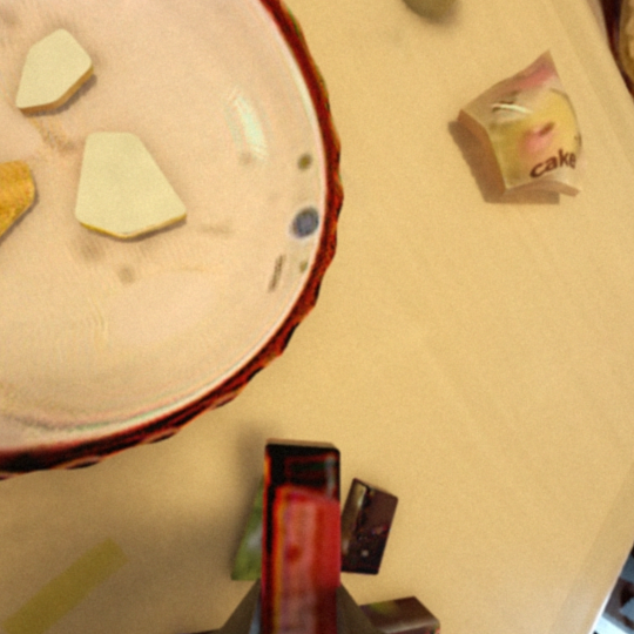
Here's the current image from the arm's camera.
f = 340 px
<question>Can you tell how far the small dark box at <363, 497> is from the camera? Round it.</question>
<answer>19 centimetres</answer>
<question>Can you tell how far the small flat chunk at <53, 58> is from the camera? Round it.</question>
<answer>13 centimetres</answer>
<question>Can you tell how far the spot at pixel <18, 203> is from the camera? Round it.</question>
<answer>12 centimetres</answer>
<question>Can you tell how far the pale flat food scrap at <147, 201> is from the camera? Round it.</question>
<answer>14 centimetres</answer>
